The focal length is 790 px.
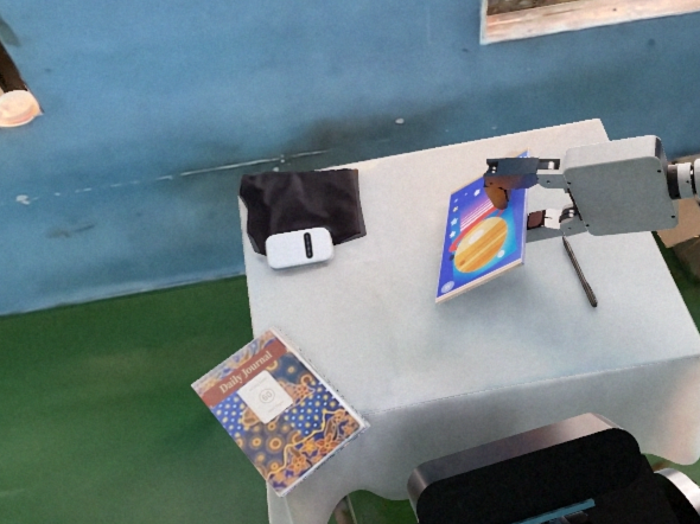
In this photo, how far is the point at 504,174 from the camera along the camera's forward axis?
110.0 centimetres

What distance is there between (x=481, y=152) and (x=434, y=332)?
0.377m

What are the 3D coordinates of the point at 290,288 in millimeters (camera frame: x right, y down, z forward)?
(-95, 43, 1274)

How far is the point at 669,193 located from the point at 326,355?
53.8 cm

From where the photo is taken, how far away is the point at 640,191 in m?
1.052

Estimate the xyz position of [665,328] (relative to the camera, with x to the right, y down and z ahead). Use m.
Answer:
(0.467, 0.099, 1.156)

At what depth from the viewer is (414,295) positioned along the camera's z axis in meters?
1.239

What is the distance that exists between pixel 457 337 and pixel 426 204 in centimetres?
26.4

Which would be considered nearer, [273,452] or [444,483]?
[444,483]

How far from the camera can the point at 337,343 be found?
3.955ft

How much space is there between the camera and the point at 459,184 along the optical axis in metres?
1.361

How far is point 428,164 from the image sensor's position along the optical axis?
1396 mm

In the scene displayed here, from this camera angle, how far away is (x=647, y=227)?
3.634 feet

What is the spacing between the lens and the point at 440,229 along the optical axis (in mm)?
1309

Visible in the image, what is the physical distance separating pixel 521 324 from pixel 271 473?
1.401 ft

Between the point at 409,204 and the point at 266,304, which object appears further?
the point at 409,204

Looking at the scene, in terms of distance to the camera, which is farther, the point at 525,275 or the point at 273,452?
the point at 525,275
